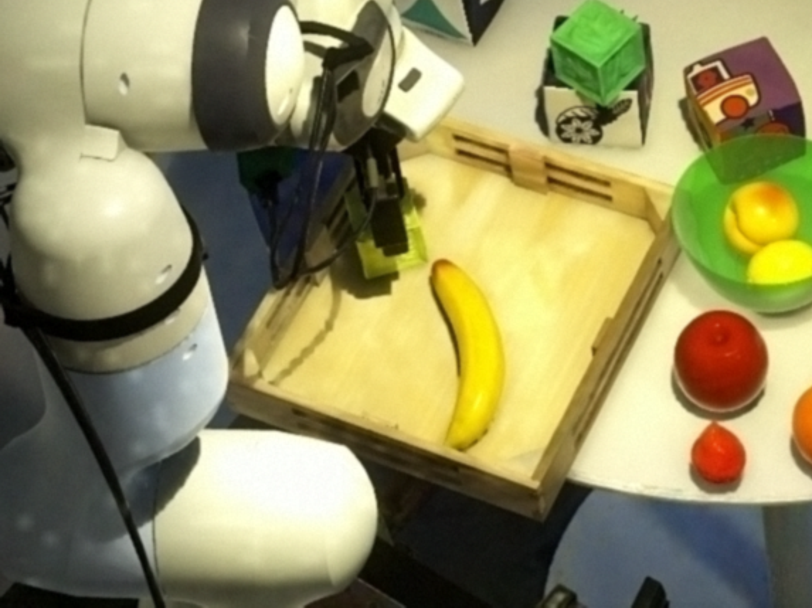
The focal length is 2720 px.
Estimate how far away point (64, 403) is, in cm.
160.3
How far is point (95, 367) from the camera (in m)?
1.56
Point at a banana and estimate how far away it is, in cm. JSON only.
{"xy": [462, 428], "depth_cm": 212.7}
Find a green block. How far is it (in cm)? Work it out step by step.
Position in the image: (608, 58)
Endpoints: (566, 19), (629, 82)
Apparent size = sqrt((629 - 566)^2 + (82 - 19)^2) = 89 px
Physical size ≈ 7.5 cm
Distance = focal length * physical size / apparent size = 2720 * 7.5 / 89 = 229.2 cm
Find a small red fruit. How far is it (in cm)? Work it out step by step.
Position in the image: (723, 457)
Endpoints: (695, 440), (742, 472)
Apparent size = sqrt((742 - 695)^2 + (472 - 440)^2) = 57 px
Physical size ≈ 4.3 cm
Distance = focal length * physical size / apparent size = 2720 * 4.3 / 57 = 205.2 cm
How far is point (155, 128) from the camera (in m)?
1.53
